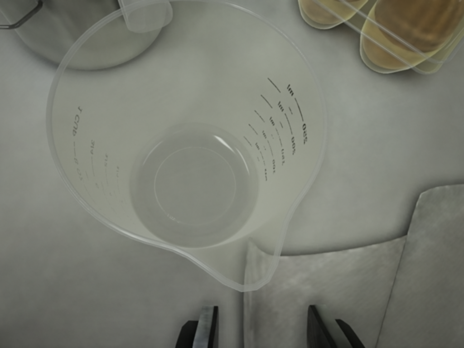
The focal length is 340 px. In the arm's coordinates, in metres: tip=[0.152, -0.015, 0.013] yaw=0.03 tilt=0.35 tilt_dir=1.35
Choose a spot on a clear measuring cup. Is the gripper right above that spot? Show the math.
Clear measuring cup: pixel (208, 152)
Spot straight below the gripper: (256, 319)
Gap right in the picture ≈ -0.024 m
Gap up in the picture ≈ 0.085 m
Picture right, in the arm's axes = (cos(yaw), sin(yaw)) = (cos(0.03), sin(0.03)) = (1.000, 0.030)
Picture up, in the arm's axes = (-sin(yaw), cos(yaw)) = (-0.030, 1.000)
Move = gap right × picture right + gap up × picture up = -0.024 × (1.000, 0.030) + 0.085 × (-0.030, 1.000) = (-0.027, 0.084) m
New position = tip + move = (0.152, -0.015) + (-0.027, 0.084) = (0.125, 0.069) m
Length of the move = √((-0.027)² + 0.084²) = 0.088 m
Lined up (within 0.02 m)? 0.088 ≥ 0.02, so no
